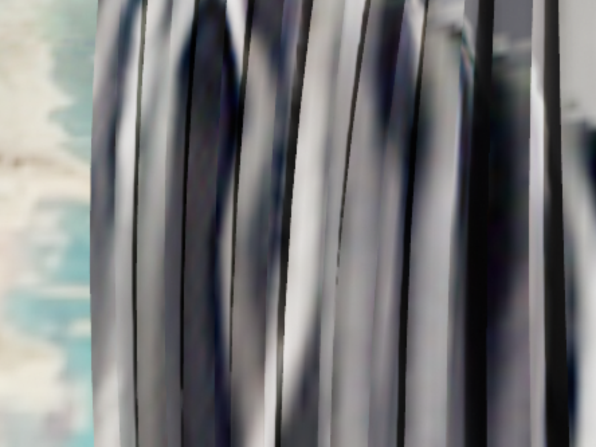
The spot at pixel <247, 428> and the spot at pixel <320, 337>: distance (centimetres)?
0.9 cm
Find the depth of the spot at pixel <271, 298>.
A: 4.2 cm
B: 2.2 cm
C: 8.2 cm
C
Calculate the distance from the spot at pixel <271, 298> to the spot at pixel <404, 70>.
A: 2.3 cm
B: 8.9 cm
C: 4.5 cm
A
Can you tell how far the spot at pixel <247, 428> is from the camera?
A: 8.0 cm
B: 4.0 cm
A
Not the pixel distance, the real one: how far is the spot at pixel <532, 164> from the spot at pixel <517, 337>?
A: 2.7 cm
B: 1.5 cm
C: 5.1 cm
B
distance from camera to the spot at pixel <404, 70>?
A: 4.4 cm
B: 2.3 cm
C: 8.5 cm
C
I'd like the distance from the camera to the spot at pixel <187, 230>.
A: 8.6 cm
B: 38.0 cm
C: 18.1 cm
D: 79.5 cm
A
